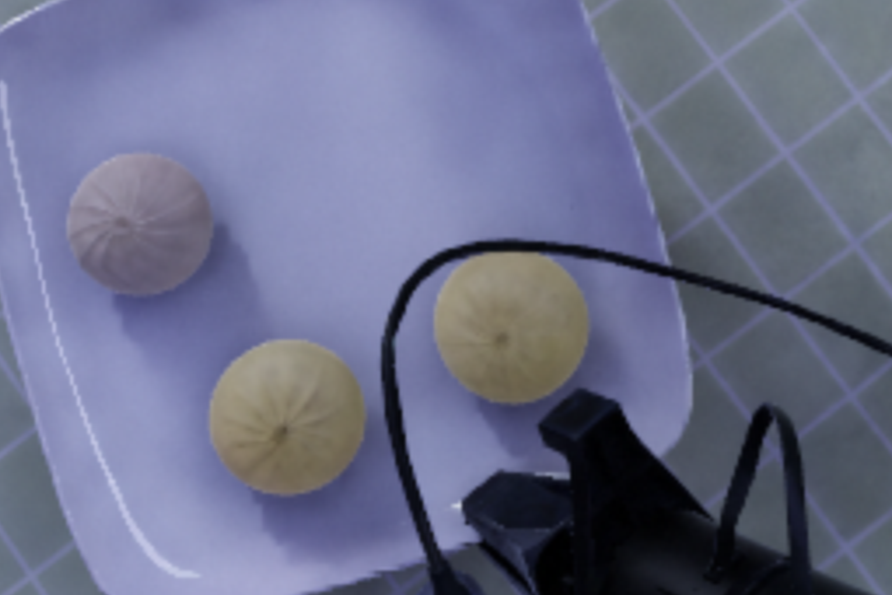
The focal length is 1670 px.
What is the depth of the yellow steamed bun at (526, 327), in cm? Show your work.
Physical size ≈ 5.4 cm
Opposite edges: (434, 327), (587, 327)
Size in the image = 587 − 434 = 153 px
Distance = focal length × physical size ÷ size in the image = 1670 × 5.4 ÷ 153 = 58.9 cm
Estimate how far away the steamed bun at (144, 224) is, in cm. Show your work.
Physical size ≈ 5.1 cm
Opposite edges: (66, 224), (212, 224)
Size in the image = 212 − 66 = 146 px
Distance = focal length × physical size ÷ size in the image = 1670 × 5.1 ÷ 146 = 58.3 cm
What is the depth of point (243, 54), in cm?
63.6
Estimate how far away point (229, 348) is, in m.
0.619
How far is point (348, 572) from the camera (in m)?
0.595
